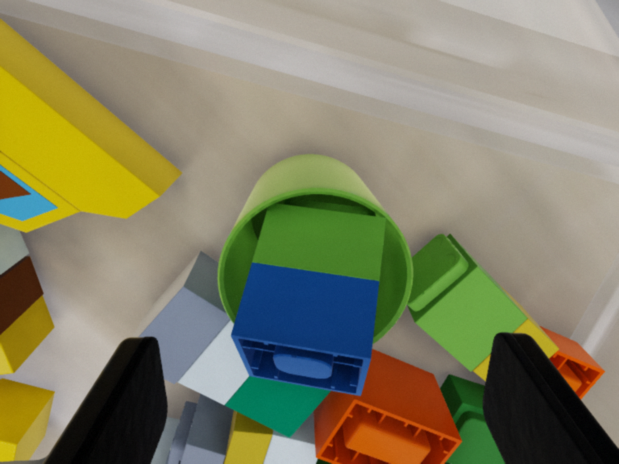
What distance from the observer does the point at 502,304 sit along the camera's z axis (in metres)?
0.16

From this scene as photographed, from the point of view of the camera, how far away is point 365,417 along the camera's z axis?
0.572ft

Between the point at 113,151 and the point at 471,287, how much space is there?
0.420 ft

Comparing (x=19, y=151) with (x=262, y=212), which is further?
(x=262, y=212)

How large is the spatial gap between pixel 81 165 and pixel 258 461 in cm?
13.4

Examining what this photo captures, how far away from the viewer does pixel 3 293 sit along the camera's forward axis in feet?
0.55

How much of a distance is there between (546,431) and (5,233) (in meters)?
0.18

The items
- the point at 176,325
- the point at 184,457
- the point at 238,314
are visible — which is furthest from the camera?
the point at 184,457

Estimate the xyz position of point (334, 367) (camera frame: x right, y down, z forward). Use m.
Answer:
(0.007, 0.038, 0.126)

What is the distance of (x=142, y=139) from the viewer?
0.17 meters

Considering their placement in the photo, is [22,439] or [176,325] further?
[22,439]

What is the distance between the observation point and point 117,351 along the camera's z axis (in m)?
0.08

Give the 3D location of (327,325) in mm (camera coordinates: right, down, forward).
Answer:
(4, 21, 103)

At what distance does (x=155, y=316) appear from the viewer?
164mm

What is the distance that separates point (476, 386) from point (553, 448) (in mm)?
153

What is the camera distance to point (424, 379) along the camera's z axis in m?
0.20

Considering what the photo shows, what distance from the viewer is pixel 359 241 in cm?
11.5
